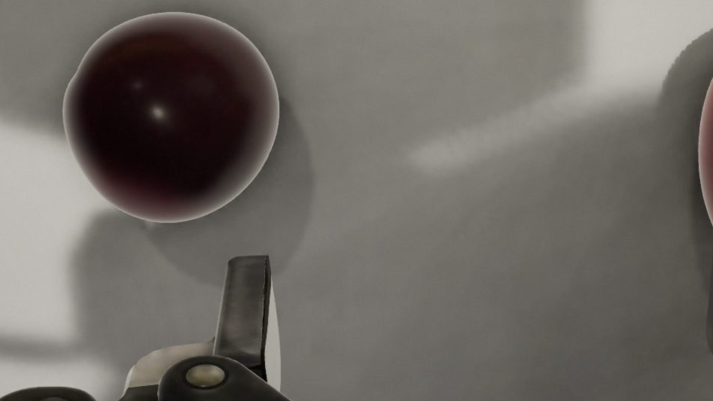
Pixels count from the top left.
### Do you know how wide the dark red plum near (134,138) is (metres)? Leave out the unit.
0.050

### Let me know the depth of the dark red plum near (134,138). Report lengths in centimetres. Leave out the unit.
20.8

